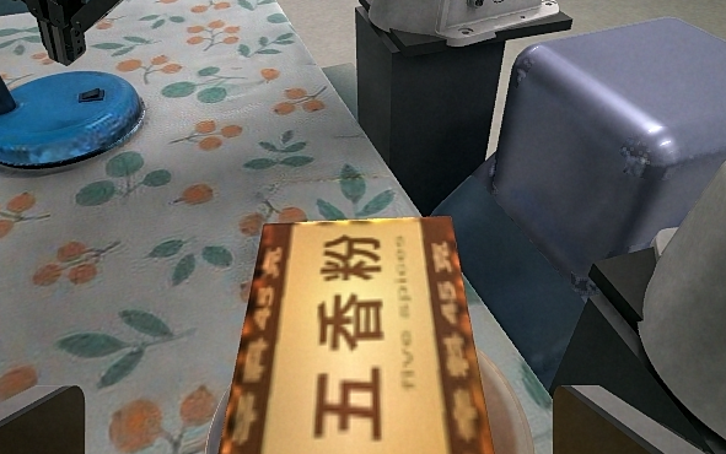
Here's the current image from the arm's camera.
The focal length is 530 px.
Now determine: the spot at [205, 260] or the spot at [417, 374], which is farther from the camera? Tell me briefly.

The spot at [205, 260] is the farther one.

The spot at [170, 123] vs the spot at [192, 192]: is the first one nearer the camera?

No

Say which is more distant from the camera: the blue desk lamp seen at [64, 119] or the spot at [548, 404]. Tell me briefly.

The blue desk lamp seen at [64, 119] is the more distant one.

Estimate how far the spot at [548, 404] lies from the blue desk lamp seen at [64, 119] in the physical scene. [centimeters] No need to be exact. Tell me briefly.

It's about 42 cm.

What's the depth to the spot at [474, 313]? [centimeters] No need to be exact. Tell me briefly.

Around 32 cm.

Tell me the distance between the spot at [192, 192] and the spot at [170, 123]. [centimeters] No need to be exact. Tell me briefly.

Straight line: 11 cm.

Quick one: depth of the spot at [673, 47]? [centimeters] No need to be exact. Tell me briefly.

That's 51 cm.

